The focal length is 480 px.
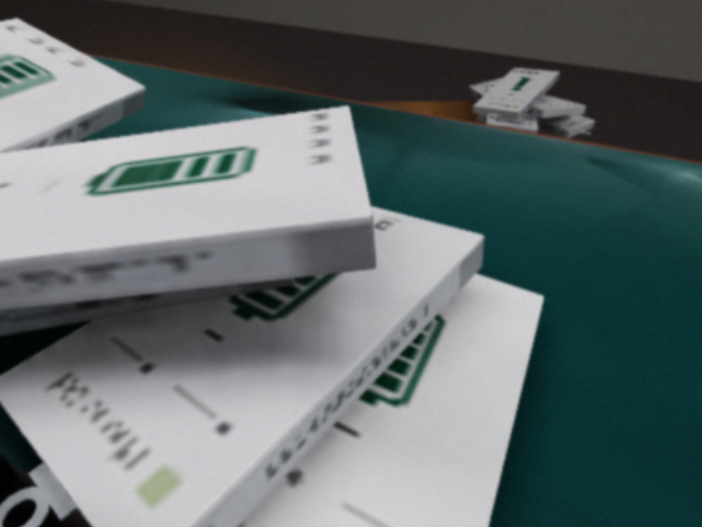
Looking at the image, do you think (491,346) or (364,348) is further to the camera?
(491,346)

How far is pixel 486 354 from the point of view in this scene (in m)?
0.15

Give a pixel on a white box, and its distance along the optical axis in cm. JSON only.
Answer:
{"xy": [545, 110], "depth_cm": 76.3}

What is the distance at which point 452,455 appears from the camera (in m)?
0.12

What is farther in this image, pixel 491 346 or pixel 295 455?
pixel 491 346

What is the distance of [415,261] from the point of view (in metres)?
0.15

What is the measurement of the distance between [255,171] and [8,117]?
13.3 centimetres

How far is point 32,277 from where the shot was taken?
0.317ft

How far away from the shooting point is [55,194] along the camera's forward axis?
12.1cm

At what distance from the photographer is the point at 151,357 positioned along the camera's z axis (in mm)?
125

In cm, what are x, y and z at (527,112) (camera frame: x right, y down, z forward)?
(28.2, -24.3, 79.6)

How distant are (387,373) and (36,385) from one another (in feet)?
0.31

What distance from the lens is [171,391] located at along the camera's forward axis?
114mm

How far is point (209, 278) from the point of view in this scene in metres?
0.10

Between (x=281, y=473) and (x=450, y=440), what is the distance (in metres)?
0.05

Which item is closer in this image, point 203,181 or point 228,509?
point 228,509

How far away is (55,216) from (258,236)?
54 mm

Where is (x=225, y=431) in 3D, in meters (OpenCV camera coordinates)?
(-0.028, 0.037, 0.104)
